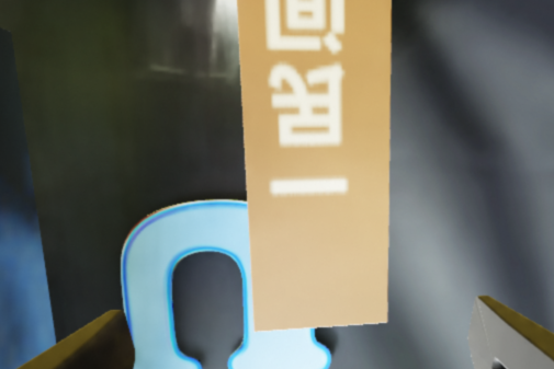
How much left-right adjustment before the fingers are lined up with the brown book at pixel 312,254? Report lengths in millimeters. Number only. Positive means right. 2
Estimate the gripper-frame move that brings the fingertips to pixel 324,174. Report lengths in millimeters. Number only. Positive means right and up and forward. [7, 19, 39]
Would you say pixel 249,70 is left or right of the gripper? left
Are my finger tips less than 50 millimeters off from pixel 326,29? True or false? false
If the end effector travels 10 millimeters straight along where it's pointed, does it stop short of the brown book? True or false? true
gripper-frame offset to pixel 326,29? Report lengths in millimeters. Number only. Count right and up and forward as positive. [8, 56, 51]
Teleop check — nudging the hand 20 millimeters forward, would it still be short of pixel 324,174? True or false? true
